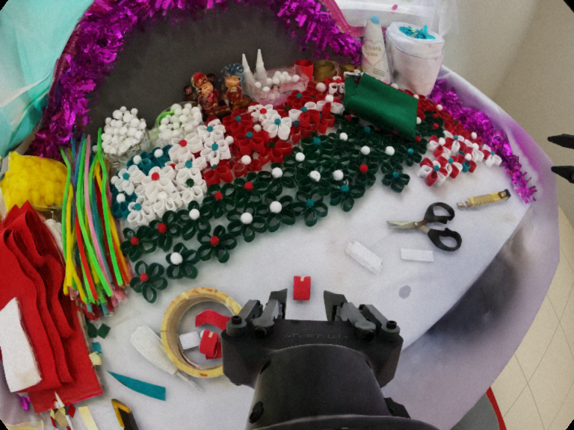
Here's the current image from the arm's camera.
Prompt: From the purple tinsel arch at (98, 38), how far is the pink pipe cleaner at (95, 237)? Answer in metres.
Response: 0.270

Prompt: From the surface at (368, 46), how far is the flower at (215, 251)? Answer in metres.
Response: 0.485

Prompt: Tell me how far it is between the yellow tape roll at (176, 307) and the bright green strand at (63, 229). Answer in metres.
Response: 0.190

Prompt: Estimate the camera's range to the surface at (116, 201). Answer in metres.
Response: 0.285

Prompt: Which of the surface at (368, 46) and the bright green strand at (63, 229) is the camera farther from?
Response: surface at (368, 46)

